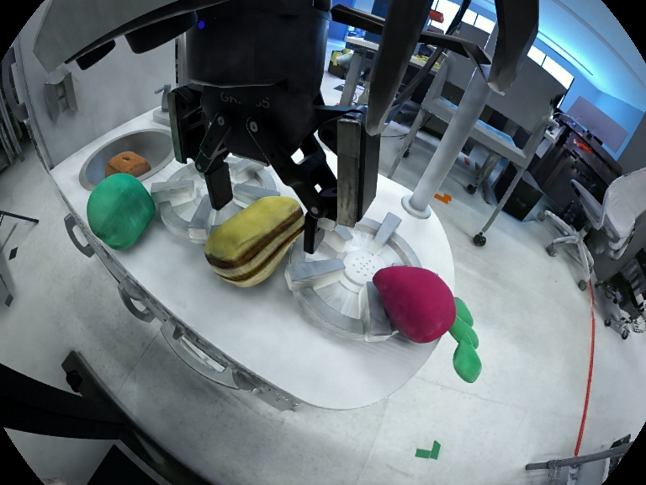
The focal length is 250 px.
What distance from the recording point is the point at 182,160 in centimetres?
16.9

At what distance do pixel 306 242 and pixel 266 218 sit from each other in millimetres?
39

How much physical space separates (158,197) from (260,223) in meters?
0.130

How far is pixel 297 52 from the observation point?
87 mm

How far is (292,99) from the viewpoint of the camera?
0.107m

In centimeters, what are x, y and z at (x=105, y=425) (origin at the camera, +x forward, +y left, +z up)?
(27.3, 42.7, -35.9)

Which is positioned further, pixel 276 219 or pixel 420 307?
pixel 276 219

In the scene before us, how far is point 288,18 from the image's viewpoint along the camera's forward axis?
0.074 metres

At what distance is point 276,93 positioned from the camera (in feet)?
0.352

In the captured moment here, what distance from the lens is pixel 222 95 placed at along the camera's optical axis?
0.121 m

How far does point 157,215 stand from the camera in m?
0.226

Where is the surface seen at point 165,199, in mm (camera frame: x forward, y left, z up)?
(223, 161, 44)

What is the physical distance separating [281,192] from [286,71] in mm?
196

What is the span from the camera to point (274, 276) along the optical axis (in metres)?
0.214

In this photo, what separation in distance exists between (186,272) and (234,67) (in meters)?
0.170

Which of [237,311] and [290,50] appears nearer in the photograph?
[290,50]

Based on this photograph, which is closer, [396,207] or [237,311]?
[237,311]
